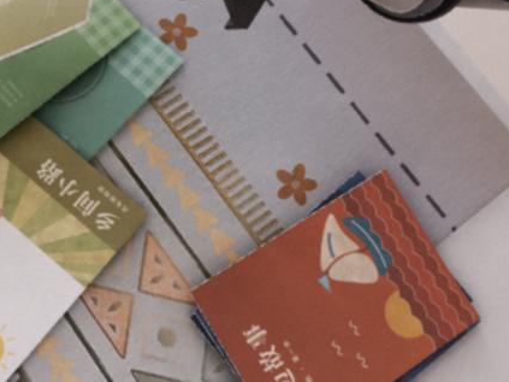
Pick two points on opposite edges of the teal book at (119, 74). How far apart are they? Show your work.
Actual size ≈ 14.6 cm
Edge pixels: (59, 138), (156, 36)
Size in pixels = √((156 - 59)² + (138 - 36)²) = 141 px
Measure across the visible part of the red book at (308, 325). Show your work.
Actual size ≈ 22.5 cm
Edge pixels: (237, 370), (434, 246)
Size in pixels = √((434 - 237)² + (370 - 246)²) = 233 px
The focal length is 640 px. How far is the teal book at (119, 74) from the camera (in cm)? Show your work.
Distance = focal length · actual size / size in pixels = 640 · 14.6 / 141 = 66.3 cm
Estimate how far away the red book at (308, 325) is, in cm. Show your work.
Distance = focal length · actual size / size in pixels = 640 · 22.5 / 233 = 61.8 cm
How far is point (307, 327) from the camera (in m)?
0.595
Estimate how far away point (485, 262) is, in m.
0.641
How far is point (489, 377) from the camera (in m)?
0.615
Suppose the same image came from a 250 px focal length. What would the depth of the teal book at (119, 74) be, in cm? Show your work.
Distance = focal length · actual size / size in pixels = 250 · 14.6 / 141 = 25.9 cm
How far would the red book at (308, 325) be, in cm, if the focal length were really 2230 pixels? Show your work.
Distance = focal length · actual size / size in pixels = 2230 · 22.5 / 233 = 215.3 cm
